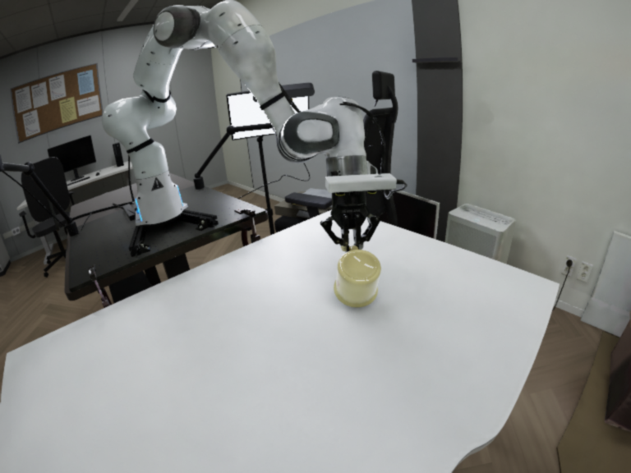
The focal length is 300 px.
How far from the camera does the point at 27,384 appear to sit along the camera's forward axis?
390 millimetres

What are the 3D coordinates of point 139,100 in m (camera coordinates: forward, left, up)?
(0.702, 0.497, 0.384)

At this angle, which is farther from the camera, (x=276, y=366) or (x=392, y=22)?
(x=392, y=22)

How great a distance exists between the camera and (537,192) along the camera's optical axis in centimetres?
140.0

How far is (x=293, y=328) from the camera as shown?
0.58 meters

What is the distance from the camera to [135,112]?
0.69 metres

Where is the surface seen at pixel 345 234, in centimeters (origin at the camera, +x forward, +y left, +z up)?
(65.2, -6.4, 0.4)

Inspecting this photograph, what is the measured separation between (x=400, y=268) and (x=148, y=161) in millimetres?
758

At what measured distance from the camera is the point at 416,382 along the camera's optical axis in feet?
1.42

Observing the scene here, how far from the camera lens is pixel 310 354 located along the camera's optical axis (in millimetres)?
514

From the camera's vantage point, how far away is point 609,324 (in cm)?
114.2

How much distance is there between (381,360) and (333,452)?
0.611 feet

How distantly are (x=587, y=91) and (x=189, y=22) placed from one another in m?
1.73

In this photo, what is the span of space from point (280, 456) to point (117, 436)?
269mm

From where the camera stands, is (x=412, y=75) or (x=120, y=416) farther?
(x=412, y=75)

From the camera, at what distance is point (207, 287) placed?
2.376 feet
